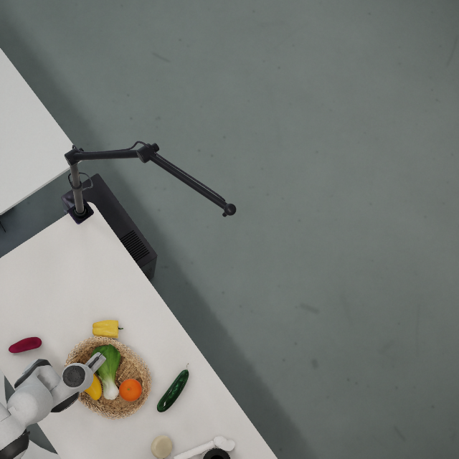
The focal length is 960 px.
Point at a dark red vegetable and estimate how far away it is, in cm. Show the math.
Pixel: (24, 343)
Edge pixels: (8, 348), (41, 340)
Size in pixels = sqrt((41 - 8)**2 + (348 - 340)**2) = 34 px
True size ~ 11.5 cm
Distance from the camera = focal length * true size / size in pixels = 960 * 11.5 / 34 = 324.7 cm
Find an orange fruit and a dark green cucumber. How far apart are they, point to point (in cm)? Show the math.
Orange fruit: at (129, 387), depth ~ 325.2 cm
Dark green cucumber: at (168, 401), depth ~ 329.0 cm
Gap across the image ~ 14.2 cm
Depth gap = 329.0 - 325.2 = 3.8 cm
Total distance = sqrt(gap across the image**2 + depth gap**2) = sqrt(14.2**2 + 3.8**2) = 14.7 cm
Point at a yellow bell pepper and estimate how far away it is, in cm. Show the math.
Pixel: (104, 331)
Edge pixels: (92, 329), (123, 329)
Size in pixels = 123 - 92 = 31 px
True size ~ 10.6 cm
Distance from the camera = focal length * true size / size in pixels = 960 * 10.6 / 31 = 328.3 cm
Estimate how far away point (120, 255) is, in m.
3.44
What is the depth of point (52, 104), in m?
4.34
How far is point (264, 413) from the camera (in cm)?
410.1
